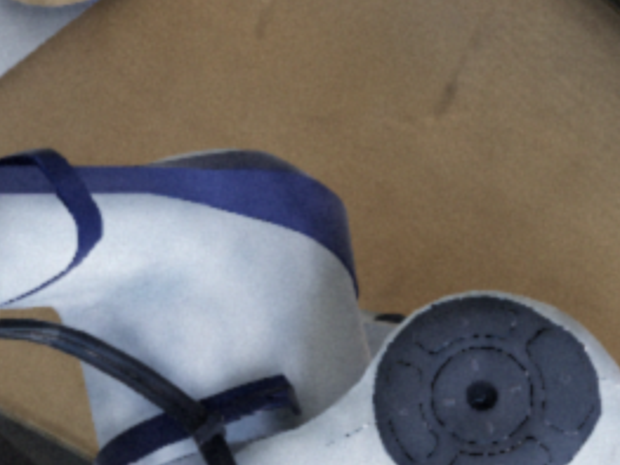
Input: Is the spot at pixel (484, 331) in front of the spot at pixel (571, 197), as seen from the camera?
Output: Yes
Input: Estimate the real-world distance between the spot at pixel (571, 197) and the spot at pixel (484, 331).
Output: 0.40 metres
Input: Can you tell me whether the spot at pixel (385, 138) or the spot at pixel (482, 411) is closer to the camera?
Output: The spot at pixel (482, 411)
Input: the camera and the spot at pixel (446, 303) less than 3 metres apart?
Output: Yes
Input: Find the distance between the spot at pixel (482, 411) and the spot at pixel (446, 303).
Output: 0.04 metres
